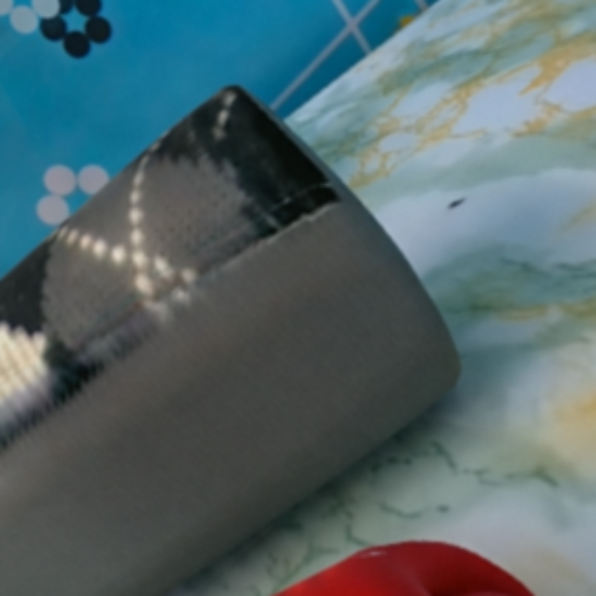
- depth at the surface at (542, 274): 139 mm
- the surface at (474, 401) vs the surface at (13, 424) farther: the surface at (474, 401)
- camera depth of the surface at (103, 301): 99 mm
